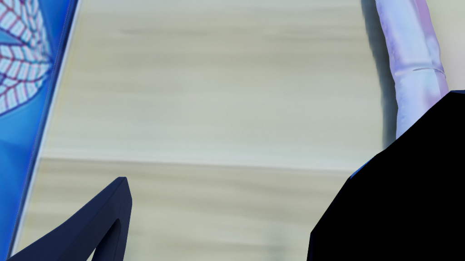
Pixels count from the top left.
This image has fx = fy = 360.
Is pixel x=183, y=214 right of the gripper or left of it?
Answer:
left
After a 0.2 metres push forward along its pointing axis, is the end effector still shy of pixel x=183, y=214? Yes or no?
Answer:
no
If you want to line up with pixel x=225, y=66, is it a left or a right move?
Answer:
left
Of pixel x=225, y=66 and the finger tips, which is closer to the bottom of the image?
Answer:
the finger tips
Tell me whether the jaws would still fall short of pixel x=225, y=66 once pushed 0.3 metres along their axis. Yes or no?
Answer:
no
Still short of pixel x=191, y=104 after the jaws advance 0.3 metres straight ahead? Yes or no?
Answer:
no
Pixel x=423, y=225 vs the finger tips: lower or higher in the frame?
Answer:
lower
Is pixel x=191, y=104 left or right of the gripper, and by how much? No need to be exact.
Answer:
left by 0.05 metres
